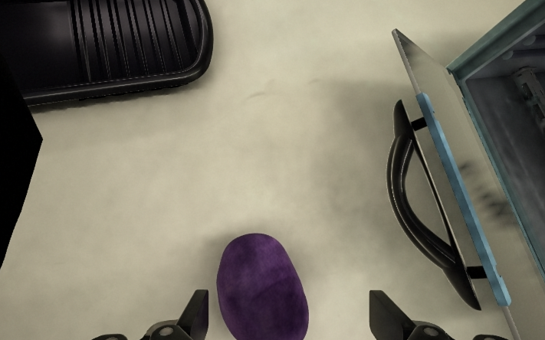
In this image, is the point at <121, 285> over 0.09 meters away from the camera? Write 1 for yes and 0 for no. 1
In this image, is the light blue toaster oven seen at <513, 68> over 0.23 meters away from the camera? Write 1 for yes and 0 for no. 1
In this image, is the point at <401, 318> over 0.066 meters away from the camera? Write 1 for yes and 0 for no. 1
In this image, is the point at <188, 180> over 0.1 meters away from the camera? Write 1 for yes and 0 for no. 1
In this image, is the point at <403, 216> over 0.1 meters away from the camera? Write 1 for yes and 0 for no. 1
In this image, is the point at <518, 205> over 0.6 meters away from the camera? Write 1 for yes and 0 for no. 0
